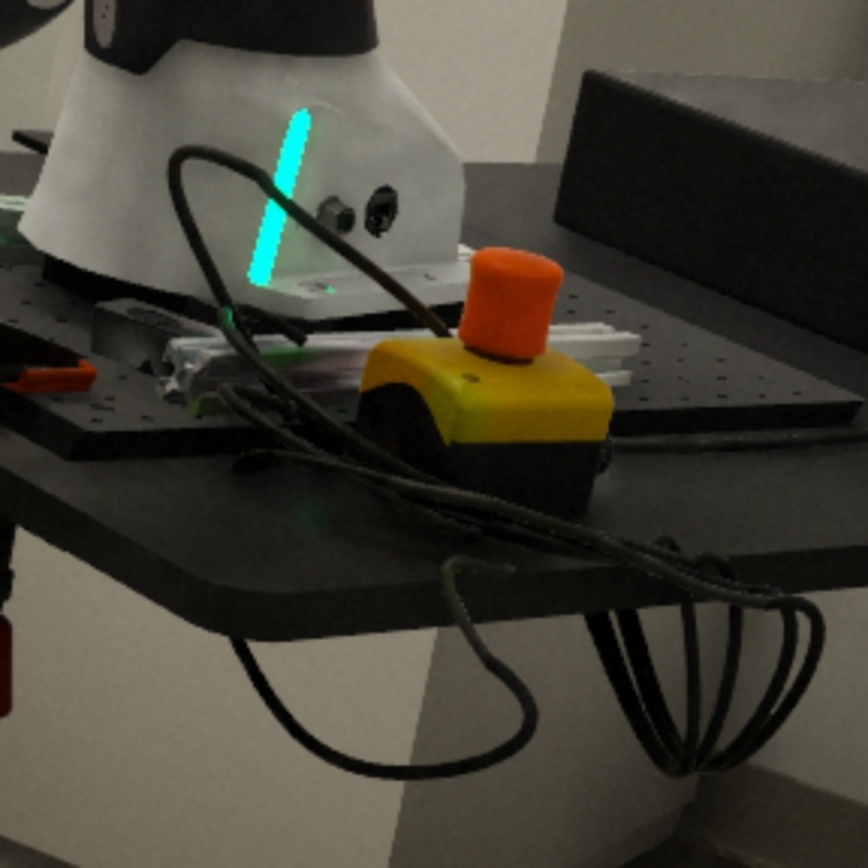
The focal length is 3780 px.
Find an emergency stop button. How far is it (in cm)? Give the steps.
Position in the image: (495, 296)
Endpoints: (499, 355), (520, 250)
Size in pixels = √((520 - 499)² + (355 - 250)²) = 107 px
True size ≈ 4.4 cm
Depth = focal length × true size / size in pixels = 3780 × 4.4 / 107 = 155.4 cm
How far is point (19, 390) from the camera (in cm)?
148.6
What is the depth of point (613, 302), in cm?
186.8
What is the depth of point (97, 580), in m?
3.181
